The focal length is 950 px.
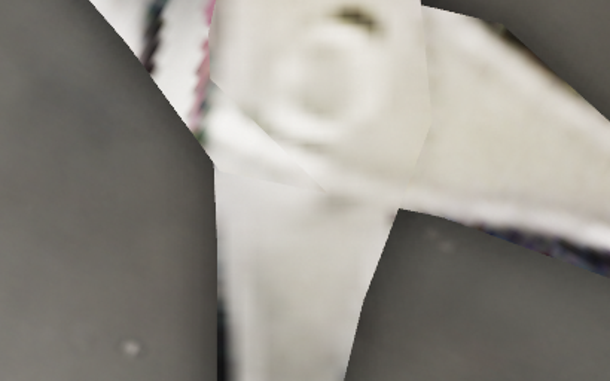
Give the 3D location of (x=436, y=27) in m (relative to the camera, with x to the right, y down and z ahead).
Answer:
(0.014, -0.018, 0.102)

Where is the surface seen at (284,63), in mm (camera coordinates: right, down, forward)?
(-2, -14, 101)

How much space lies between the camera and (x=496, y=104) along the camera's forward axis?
0.104 m

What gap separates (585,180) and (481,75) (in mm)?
17

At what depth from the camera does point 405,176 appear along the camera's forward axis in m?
0.104

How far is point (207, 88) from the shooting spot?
0.331 ft

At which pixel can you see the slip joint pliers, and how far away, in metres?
[378,75], 0.102 metres

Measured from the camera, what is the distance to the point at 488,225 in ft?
0.347

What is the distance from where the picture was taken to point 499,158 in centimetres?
10.5

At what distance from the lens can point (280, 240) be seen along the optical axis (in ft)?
0.342

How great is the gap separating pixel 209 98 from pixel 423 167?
0.081 feet

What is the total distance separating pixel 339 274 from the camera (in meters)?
0.105

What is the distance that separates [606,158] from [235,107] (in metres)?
0.041

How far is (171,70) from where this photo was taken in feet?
0.329
